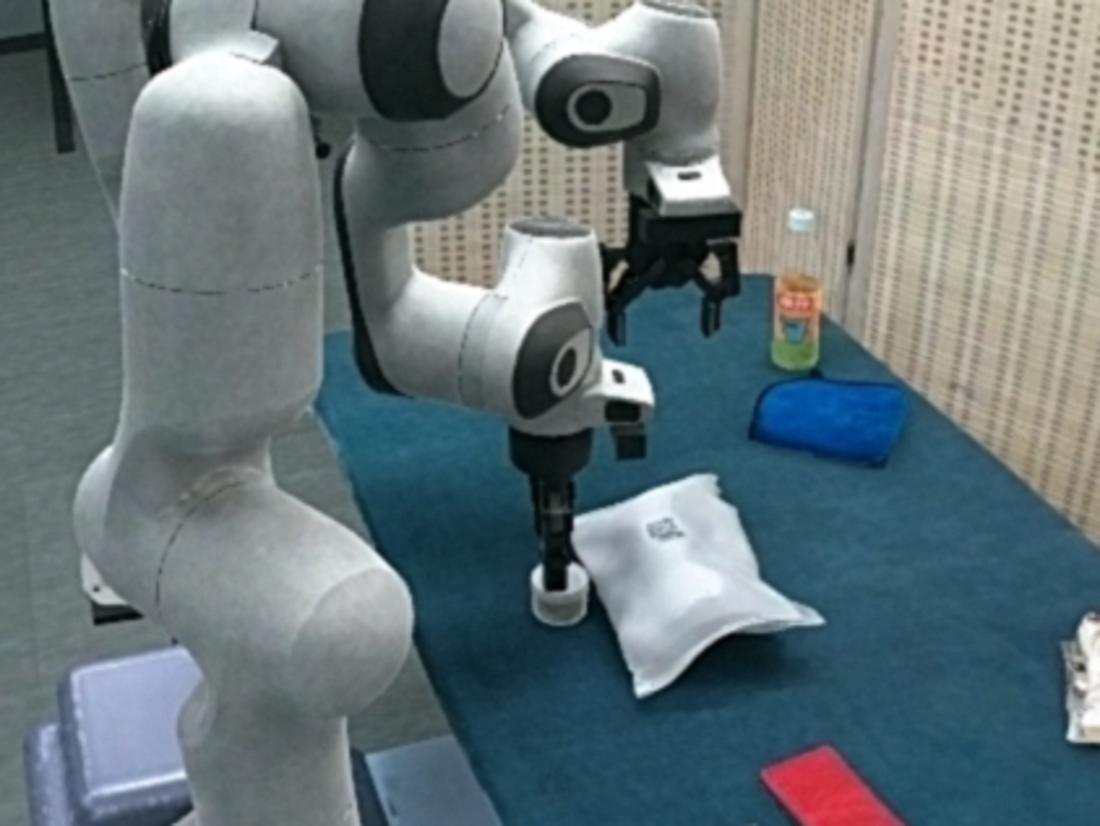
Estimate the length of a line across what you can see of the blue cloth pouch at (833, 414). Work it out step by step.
True size ≈ 17.5 cm
Edges: (756, 402), (901, 425)
Size in pixels = √((901 - 756)² + (425 - 402)²) = 147 px
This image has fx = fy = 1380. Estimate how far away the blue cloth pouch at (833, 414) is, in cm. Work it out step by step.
Depth = focal length × true size / size in pixels = 1380 × 17.5 / 147 = 164.3 cm
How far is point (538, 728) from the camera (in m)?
1.154
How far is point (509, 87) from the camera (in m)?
0.854
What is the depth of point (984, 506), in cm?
147.1
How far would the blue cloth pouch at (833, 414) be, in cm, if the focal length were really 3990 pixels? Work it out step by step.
Depth = focal length × true size / size in pixels = 3990 × 17.5 / 147 = 475.0 cm
